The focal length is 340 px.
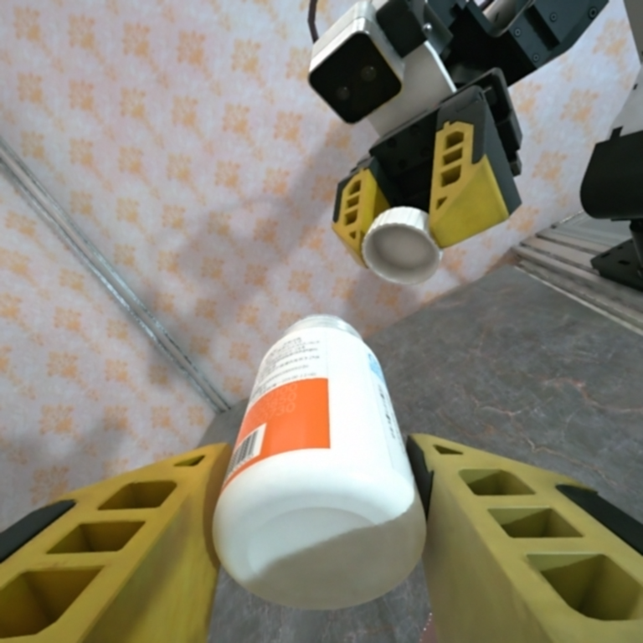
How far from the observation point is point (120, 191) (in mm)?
672

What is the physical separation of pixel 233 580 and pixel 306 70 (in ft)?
2.416

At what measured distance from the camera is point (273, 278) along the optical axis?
71.8 centimetres

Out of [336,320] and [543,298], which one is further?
[543,298]

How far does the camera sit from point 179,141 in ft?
2.072

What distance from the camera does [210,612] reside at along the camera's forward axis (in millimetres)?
74

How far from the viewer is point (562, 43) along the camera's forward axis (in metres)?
0.244

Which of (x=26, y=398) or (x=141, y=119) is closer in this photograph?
(x=26, y=398)

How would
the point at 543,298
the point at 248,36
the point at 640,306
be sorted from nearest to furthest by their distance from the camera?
the point at 640,306 → the point at 543,298 → the point at 248,36

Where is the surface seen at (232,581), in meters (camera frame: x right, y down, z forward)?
(-0.094, 0.274, 0.358)

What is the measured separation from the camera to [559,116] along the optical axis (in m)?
0.575

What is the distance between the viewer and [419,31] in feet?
0.557

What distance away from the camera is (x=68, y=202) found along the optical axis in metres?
0.687

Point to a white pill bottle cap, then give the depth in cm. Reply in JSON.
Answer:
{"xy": [385, 249], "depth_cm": 19.6}

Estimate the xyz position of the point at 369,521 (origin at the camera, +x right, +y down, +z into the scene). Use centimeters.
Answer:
(0.9, 3.6, 6.2)

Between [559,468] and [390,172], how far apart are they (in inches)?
10.25

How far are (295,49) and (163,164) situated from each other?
0.311m

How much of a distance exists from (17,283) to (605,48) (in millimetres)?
1028
